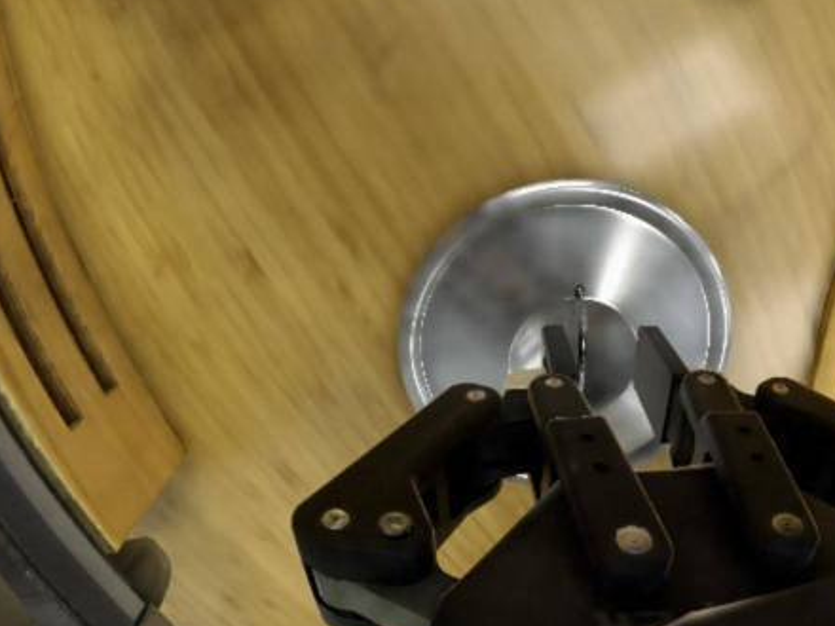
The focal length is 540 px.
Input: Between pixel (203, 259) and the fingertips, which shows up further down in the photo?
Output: The fingertips.
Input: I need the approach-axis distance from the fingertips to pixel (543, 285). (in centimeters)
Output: About 1.1 centimeters.
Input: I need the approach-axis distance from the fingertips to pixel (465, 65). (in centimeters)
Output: About 1.7 centimeters.
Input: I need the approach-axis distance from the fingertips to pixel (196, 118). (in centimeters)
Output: About 1.6 centimeters.
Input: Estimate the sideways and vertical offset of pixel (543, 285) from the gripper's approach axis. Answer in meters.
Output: Left by 0.018 meters and up by 0.019 meters.
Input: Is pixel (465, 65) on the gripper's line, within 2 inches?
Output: No.
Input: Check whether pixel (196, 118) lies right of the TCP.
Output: No.
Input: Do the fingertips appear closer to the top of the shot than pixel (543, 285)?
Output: No.
